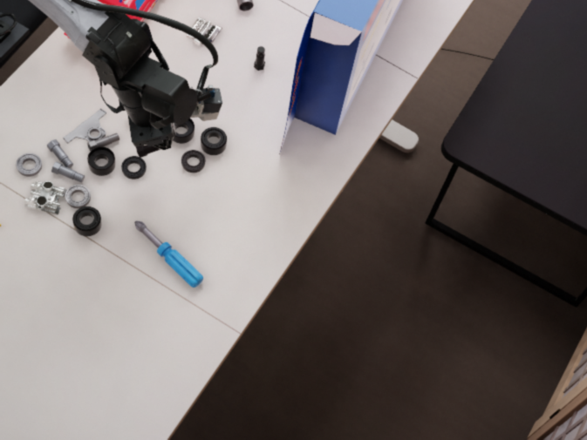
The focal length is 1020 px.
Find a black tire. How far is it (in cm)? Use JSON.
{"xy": [213, 149], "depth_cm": 174.2}
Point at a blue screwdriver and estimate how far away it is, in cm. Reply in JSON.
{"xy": [178, 267], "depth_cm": 163.1}
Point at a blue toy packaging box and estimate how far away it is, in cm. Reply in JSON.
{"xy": [330, 63], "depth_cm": 164.2}
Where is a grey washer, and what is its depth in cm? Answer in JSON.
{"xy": [69, 200], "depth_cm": 167.7}
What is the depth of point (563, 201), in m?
2.176
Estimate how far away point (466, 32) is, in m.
2.905
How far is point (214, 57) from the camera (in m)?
1.477
